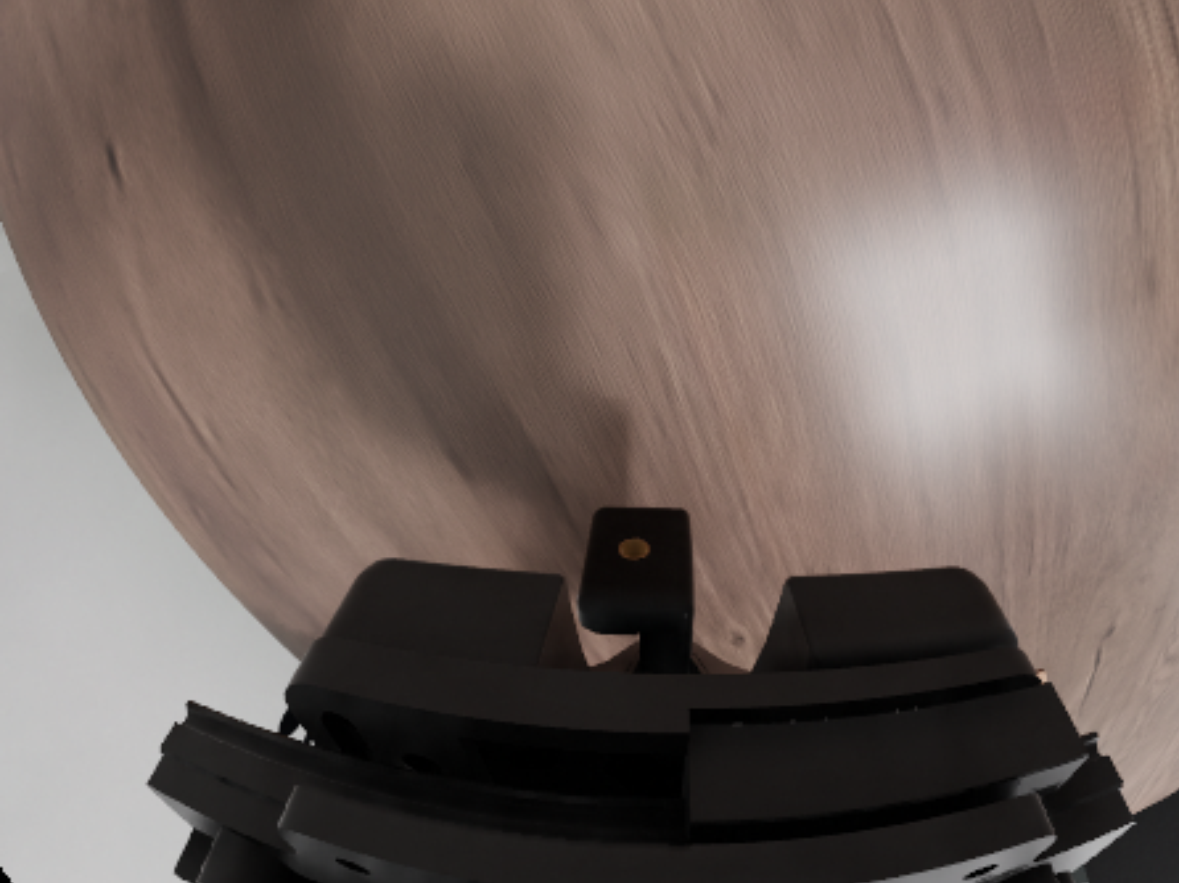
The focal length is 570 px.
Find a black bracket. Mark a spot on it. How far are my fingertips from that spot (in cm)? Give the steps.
Where the fingertips would meet: at (663, 653), depth ≈ 14.7 cm
Black bracket: at (625, 551), depth ≈ 12.5 cm
Ahead = object depth - fingertip depth = 12.5 - 14.7 = -2.2 cm
Right of the fingertips ≈ -0.8 cm
Down from the fingertips ≈ -3.7 cm
Total distance = √(ahead² + right² + down²) = √((-2.2)² + (-0.8)² + (-3.7)²) = 4.4 cm
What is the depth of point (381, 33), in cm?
11.1
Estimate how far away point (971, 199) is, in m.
0.128
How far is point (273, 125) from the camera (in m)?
0.120
